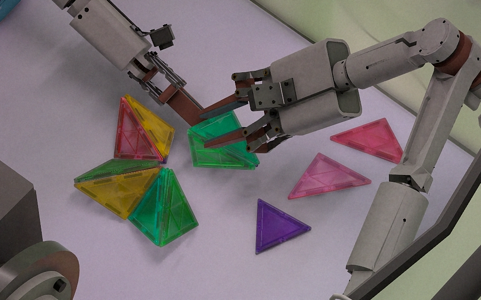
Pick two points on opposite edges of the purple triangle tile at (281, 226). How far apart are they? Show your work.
Physical span: about 6.3 cm
Edges: (256, 226), (311, 228)
Apparent span = sqrt((311 - 256)^2 + (228 - 226)^2) = 55 px
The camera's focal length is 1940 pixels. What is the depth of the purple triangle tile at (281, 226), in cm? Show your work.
Depth = focal length * physical span / apparent span = 1940 * 6.3 / 55 = 222.2 cm
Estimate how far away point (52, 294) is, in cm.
158.5
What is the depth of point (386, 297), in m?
1.019
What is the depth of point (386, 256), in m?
1.911
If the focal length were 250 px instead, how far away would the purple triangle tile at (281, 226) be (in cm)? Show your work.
Depth = focal length * physical span / apparent span = 250 * 6.3 / 55 = 28.6 cm
